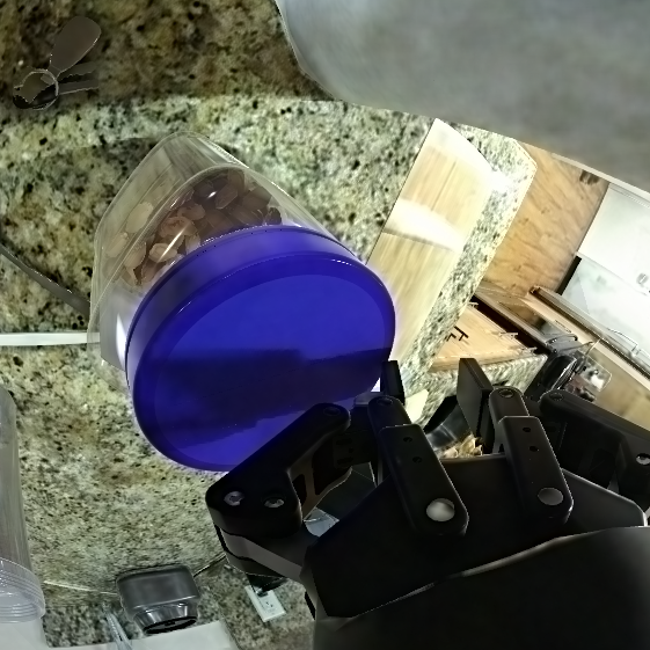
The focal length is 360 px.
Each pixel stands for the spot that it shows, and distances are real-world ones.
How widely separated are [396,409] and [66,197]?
24.1 centimetres

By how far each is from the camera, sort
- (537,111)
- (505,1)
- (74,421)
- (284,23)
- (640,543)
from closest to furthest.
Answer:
(640,543), (505,1), (537,111), (284,23), (74,421)

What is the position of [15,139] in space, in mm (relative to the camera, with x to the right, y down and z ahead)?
(-201, -111, 147)

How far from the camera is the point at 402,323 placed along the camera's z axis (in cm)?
63.9

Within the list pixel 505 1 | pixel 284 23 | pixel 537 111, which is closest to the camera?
pixel 505 1

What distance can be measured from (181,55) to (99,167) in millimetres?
92

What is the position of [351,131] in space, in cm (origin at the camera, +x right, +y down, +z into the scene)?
(2.1, -16.2, 27.0)

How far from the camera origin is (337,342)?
0.458 feet

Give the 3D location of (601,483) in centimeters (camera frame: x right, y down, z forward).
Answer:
(8.8, 5.4, 8.5)

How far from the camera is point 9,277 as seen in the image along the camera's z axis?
0.632ft

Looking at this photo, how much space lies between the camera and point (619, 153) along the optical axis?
0.088 m

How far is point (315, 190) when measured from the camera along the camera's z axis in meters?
0.289

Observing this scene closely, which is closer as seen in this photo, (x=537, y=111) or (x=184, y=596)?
(x=537, y=111)

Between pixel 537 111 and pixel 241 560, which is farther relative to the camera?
pixel 537 111

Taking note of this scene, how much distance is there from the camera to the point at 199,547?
0.582m

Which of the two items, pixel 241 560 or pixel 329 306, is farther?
pixel 329 306

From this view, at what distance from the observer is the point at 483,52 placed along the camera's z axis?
0.324 feet

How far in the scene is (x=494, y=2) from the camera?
2.98 inches

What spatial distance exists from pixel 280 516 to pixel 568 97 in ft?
0.504

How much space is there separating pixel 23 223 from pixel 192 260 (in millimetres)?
188

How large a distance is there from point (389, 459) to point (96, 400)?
0.316m

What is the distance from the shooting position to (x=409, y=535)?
0.217ft

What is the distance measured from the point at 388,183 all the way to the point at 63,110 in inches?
11.17
